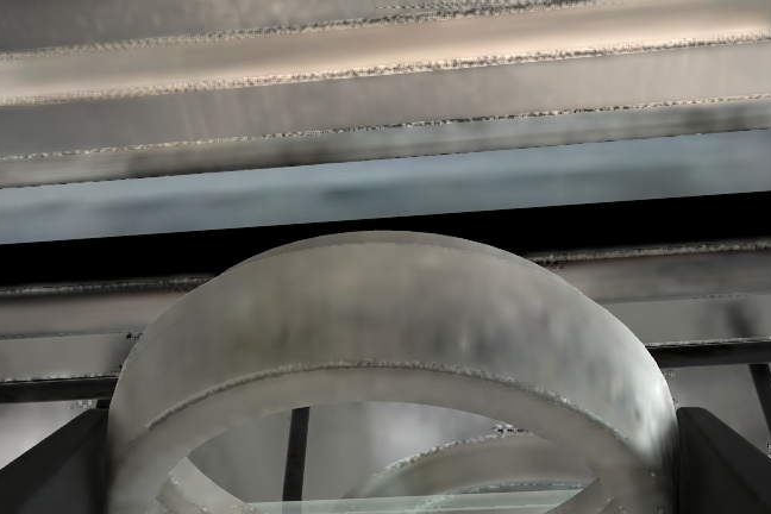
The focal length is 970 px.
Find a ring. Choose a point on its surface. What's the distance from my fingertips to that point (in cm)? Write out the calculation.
Where the fingertips would meet: at (390, 448), depth ≈ 11.1 cm
Ring: at (268, 327), depth ≈ 8.9 cm
Forward = object depth - fingertip depth = 8.9 - 11.1 = -2.2 cm
Right of the fingertips ≈ -1.2 cm
Down from the fingertips ≈ -1.6 cm
Total distance = √(forward² + right² + down²) = √((-2.2)² + (-1.2)² + (-1.6)²) = 3.0 cm
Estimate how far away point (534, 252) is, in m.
0.211
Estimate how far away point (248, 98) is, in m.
0.177
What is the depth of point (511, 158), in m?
0.247
